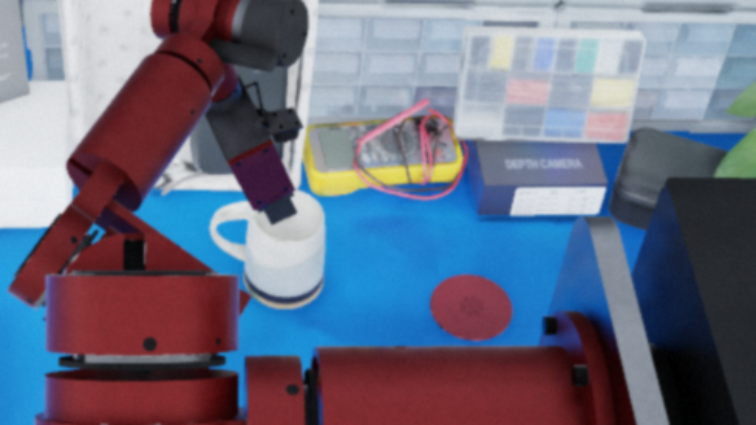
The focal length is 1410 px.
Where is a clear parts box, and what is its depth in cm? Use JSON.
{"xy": [531, 99], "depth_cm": 155.4}
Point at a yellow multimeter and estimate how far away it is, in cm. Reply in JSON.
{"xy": [325, 173], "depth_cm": 154.9}
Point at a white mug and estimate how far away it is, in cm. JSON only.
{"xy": [300, 278], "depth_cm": 143.6}
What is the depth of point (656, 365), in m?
0.711
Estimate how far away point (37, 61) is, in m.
1.544
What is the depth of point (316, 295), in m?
1.475
